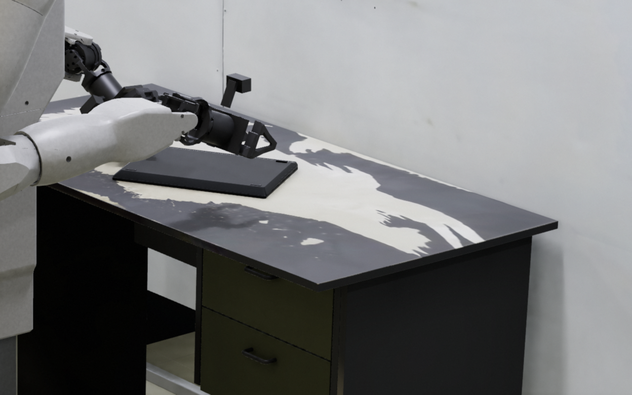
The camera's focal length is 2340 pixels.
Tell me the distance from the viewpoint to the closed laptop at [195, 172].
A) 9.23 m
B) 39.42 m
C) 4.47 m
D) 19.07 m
C

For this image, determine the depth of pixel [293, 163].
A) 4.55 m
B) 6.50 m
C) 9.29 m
A

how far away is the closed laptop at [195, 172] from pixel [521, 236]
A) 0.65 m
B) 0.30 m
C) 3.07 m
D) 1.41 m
A

